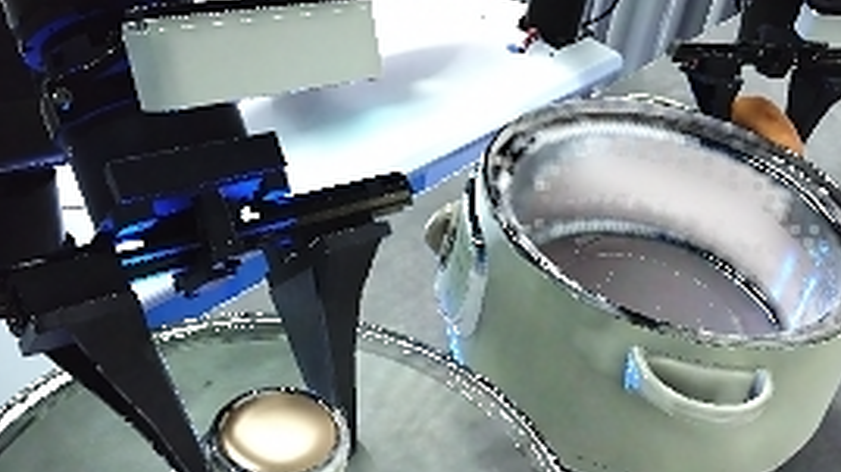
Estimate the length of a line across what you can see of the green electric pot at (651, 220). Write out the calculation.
Real size ≈ 22.9 cm
Opposite edges: (461, 200), (837, 388)
Size in pixels = √((837 - 461)² + (388 - 200)²) = 420 px
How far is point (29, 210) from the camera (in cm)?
53.0
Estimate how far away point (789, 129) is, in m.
0.703
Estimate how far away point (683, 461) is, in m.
0.490
